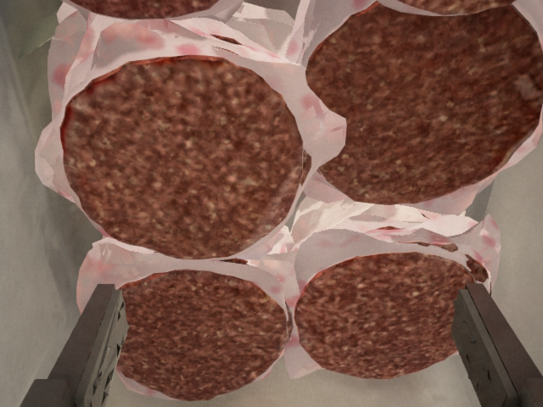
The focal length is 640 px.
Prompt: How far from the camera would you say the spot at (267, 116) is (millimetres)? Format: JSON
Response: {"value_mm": 301}

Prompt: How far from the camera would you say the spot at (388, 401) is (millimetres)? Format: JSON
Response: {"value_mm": 444}

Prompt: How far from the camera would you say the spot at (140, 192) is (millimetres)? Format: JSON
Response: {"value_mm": 323}

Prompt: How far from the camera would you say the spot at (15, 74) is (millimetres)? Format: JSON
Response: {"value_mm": 333}

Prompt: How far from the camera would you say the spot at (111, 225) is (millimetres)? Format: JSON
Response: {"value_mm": 335}

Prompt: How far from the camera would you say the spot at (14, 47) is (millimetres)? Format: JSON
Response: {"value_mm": 330}

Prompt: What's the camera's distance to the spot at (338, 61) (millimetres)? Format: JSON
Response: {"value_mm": 299}

